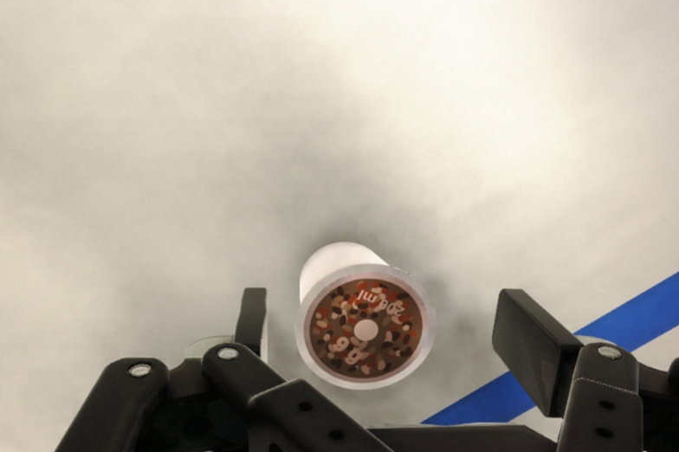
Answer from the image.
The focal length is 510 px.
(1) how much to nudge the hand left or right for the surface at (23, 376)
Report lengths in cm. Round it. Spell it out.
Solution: fourteen centimetres to the left
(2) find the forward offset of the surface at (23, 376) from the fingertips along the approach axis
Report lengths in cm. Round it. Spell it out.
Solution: four centimetres
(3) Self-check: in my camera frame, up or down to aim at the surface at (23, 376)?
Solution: down
